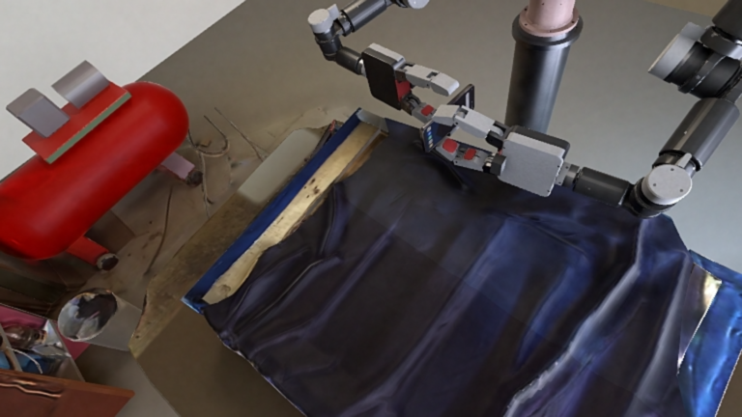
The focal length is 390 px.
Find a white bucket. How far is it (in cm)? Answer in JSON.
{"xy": [118, 328], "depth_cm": 195.9}
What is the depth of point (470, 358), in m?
0.815
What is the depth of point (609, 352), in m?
0.770
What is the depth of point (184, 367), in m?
1.161
